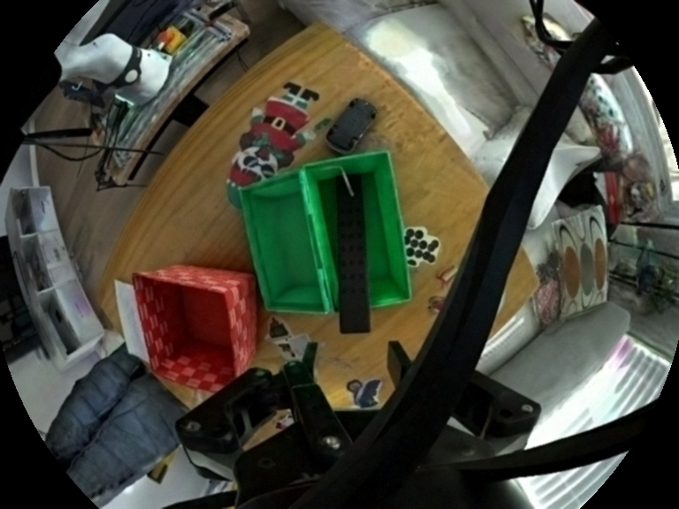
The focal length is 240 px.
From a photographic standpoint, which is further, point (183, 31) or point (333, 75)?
point (183, 31)

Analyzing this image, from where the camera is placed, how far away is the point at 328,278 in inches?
8.62

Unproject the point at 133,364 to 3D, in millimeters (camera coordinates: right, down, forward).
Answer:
(-630, 337, 494)

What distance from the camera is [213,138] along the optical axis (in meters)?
0.246

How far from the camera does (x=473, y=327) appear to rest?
17mm

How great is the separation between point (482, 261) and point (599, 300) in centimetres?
135.9

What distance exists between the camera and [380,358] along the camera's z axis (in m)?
0.297

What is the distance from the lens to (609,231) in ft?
2.151

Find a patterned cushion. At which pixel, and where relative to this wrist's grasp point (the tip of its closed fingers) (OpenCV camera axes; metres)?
(587, 255), offset (1.009, -0.063, 0.457)

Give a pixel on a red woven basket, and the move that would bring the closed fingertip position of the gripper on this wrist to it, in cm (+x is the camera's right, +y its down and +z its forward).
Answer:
[202, 345], offset (-20.2, 6.0, 12.6)

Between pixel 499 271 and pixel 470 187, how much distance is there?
290 mm

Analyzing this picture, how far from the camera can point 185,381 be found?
0.703ft

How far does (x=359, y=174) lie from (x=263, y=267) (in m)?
0.142

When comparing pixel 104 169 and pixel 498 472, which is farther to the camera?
pixel 104 169

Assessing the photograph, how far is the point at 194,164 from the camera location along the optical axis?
252 millimetres

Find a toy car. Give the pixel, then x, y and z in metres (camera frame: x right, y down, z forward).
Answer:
(352, 120), at (0.013, -0.141, 0.227)

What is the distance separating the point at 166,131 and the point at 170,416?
1504 millimetres

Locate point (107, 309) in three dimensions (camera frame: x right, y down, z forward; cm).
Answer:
(-43.2, 10.3, 29.2)

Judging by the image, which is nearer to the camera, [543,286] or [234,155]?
[234,155]

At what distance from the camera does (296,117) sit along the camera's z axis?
0.798 feet

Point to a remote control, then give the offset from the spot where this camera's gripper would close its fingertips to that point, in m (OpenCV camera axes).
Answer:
(348, 246), offset (-0.001, -0.076, 0.068)
